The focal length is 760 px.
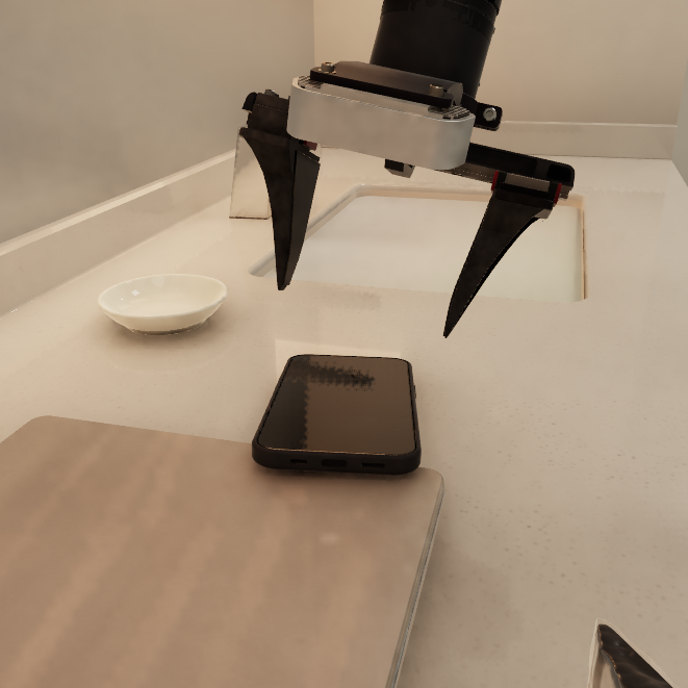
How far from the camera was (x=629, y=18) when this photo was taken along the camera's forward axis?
46.58 inches

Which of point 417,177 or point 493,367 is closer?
point 493,367

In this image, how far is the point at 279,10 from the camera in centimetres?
115.6

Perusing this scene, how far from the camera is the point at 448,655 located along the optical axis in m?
0.29

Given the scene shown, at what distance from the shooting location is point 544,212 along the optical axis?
369mm

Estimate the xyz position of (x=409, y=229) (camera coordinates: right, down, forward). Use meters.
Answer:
(0.079, -0.139, 0.919)

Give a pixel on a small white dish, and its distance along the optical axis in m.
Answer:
[130,307], 0.607 m

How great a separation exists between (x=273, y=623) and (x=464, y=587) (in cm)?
9.2

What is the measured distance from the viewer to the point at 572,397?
18.82 inches

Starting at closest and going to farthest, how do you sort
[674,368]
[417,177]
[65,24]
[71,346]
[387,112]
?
[387,112], [674,368], [71,346], [65,24], [417,177]

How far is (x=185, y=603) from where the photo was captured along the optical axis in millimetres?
278

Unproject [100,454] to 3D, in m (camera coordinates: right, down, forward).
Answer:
(-0.121, 0.055, 0.374)

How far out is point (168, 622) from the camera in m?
0.27

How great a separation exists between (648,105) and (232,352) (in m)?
0.96

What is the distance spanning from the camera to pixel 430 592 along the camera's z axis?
31.7 centimetres

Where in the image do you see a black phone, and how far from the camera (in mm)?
(380, 425), 386 mm

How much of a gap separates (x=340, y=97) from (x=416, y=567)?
188mm

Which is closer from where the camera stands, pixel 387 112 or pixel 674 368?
pixel 387 112

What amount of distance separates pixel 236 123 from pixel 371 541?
33.35 inches
